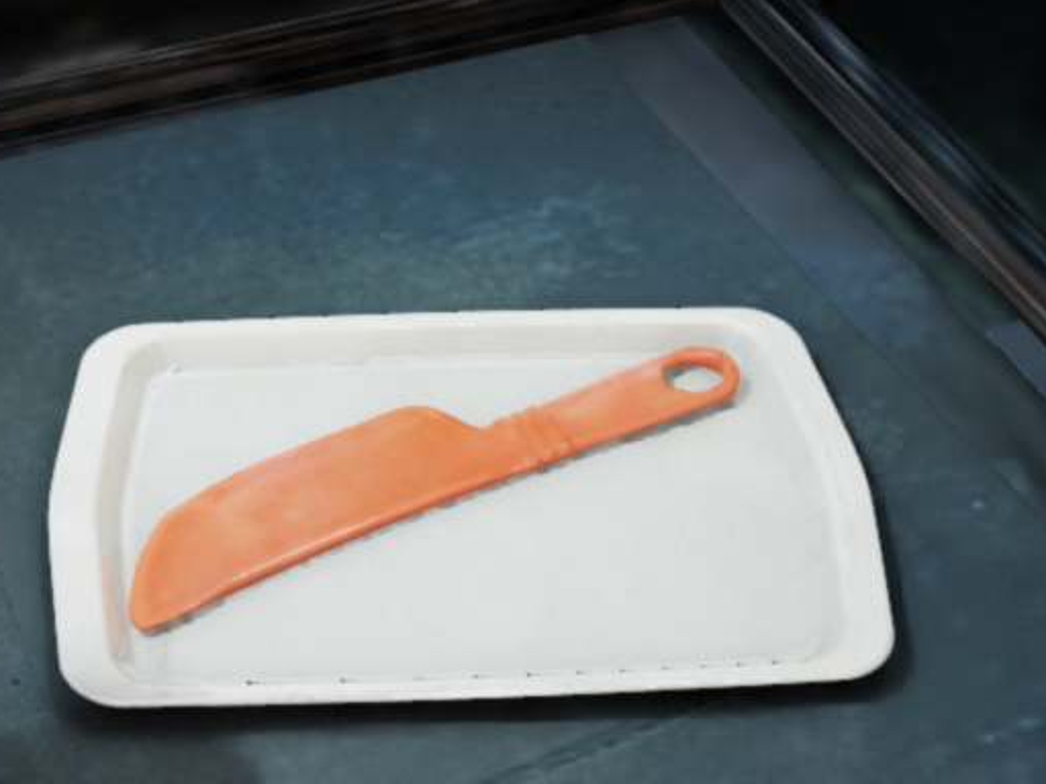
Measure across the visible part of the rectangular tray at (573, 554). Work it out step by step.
Real span ≈ 22.9 cm
Edge pixels: (49, 518), (870, 491)
Span in pixels = √((870 - 49)² + (518 - 491)²) = 821 px
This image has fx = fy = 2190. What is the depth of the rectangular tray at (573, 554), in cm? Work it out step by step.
Depth = focal length · real span / span in pixels = 2190 · 22.9 / 821 = 61.1 cm
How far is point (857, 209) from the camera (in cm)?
74.1
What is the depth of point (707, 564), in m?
0.606
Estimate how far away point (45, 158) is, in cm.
74.8
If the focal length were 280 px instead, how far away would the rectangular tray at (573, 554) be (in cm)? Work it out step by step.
Depth = focal length · real span / span in pixels = 280 · 22.9 / 821 = 7.8 cm
